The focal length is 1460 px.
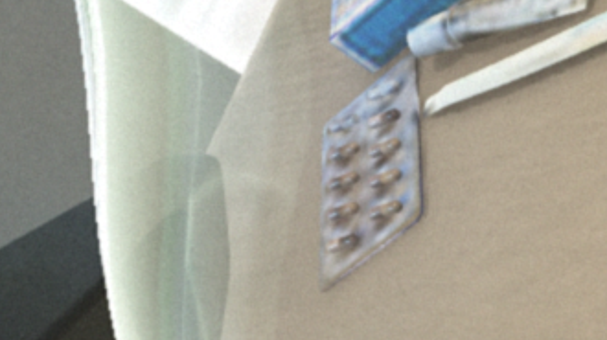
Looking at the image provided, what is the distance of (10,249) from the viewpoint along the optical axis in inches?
3.58

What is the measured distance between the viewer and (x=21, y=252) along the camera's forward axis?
90 millimetres

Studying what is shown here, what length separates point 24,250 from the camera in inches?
3.57

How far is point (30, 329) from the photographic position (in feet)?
0.257

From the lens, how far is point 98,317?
84 millimetres
